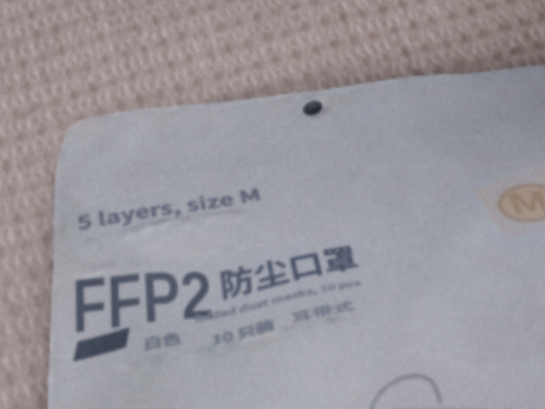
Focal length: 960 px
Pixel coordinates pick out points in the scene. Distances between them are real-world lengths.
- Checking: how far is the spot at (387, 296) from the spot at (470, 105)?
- 86 millimeters
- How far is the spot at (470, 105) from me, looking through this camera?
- 345 millimeters
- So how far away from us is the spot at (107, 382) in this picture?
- 310 millimeters
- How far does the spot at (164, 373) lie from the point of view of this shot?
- 305 millimeters
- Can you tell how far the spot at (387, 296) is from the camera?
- 299 millimeters
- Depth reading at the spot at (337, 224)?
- 320 millimeters
